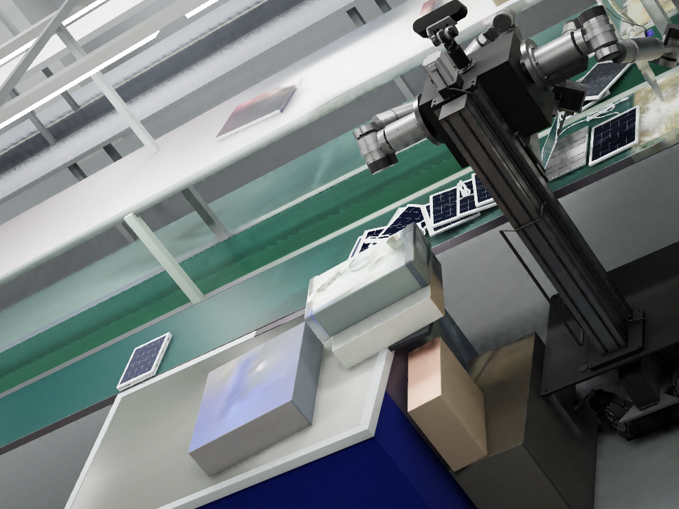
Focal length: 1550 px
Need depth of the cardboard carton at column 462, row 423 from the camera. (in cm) The camera is 423 centimetres from the cardboard carton at column 462, row 423.
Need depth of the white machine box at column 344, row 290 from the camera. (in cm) The camera is 443 centimetres from the white machine box at column 344, row 290.
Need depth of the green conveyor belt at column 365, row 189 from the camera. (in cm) The camera is 538 centimetres from the green conveyor belt at column 365, row 189.
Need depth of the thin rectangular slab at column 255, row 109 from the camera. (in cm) The camera is 528 centimetres from the thin rectangular slab at column 255, row 109.
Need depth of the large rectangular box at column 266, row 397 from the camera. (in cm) The camera is 435 centimetres from the large rectangular box at column 266, row 397.
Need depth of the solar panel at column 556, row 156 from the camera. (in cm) The camera is 468 centimetres from the solar panel at column 556, row 156.
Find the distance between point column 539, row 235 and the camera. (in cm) Its depth is about 420 centimetres.
